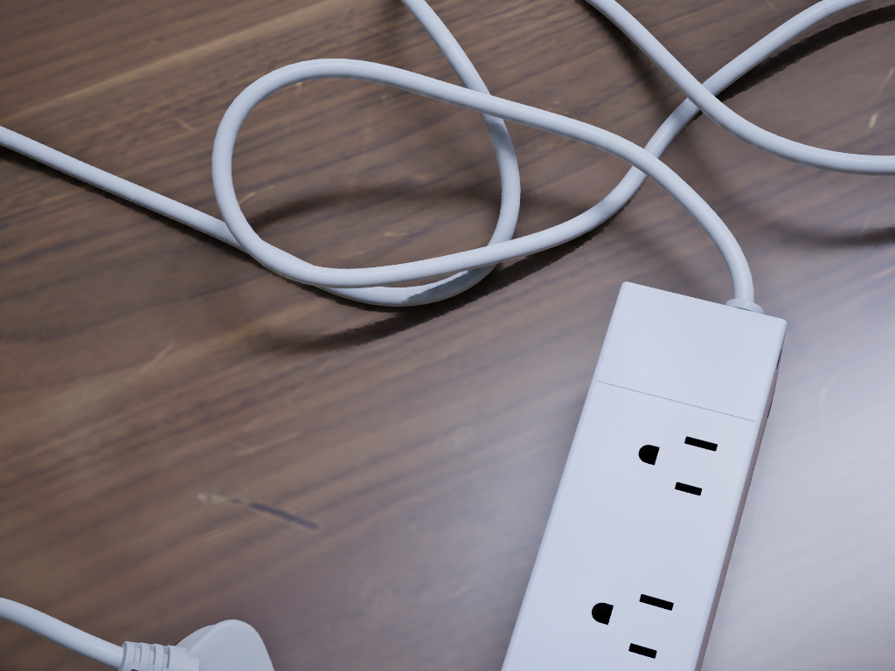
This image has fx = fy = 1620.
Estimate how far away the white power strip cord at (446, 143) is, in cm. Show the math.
Actual size ≈ 8.2 cm
Opposite edges: (446, 27), (448, 297)
Size in pixels = √((448 - 446)² + (297 - 27)²) = 270 px
Distance from the camera = focal length · actual size / size in pixels = 1620 · 8.2 / 270 = 49.2 cm
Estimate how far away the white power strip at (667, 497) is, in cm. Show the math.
Actual size ≈ 4.7 cm
Opposite edges: (563, 469), (741, 517)
Size in pixels = √((741 - 563)² + (517 - 469)²) = 184 px
Distance from the camera = focal length · actual size / size in pixels = 1620 · 4.7 / 184 = 41.4 cm
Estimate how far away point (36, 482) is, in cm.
48.9
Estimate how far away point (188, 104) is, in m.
0.540
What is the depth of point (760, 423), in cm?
41.9
